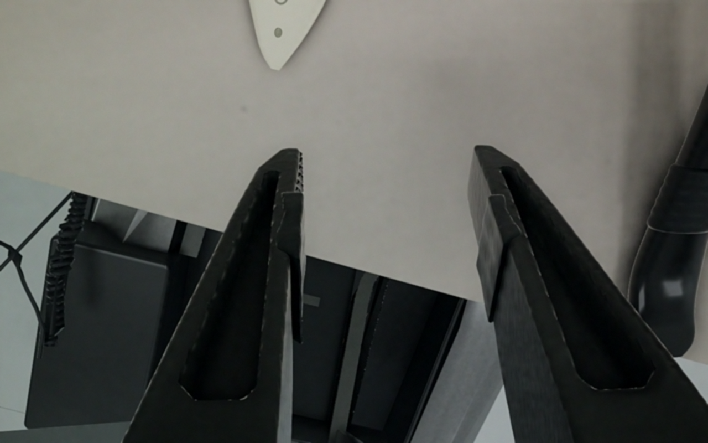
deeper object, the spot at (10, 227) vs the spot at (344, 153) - The spot at (10, 227)
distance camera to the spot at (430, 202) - 19.5 centimeters
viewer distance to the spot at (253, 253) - 10.3 centimeters
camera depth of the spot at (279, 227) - 9.9 centimeters
